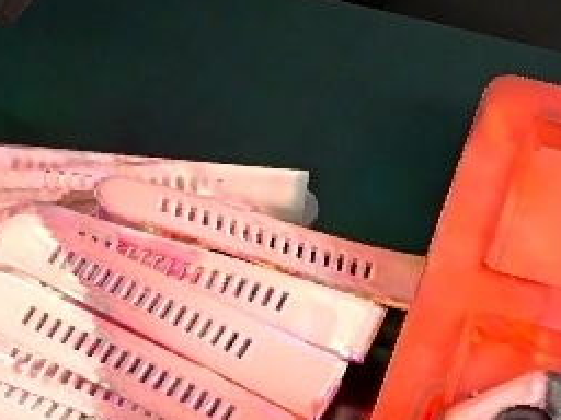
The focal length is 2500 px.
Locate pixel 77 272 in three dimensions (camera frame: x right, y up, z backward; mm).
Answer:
(-64, -20, -792)

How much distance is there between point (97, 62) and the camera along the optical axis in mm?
881

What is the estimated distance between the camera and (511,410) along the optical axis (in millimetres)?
742

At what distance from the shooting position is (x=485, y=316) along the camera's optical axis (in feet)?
2.511

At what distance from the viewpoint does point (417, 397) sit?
0.742m

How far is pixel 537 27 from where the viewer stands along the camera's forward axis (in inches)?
60.87

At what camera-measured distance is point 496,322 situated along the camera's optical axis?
2.513ft

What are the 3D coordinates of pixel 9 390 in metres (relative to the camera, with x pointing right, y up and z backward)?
(-0.083, -0.056, -0.764)

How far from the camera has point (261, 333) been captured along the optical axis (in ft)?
2.523

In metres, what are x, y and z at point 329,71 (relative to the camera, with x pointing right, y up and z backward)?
(0.017, 0.049, -0.879)

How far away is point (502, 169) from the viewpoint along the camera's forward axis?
31.44 inches

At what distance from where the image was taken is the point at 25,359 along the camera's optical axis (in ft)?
2.528
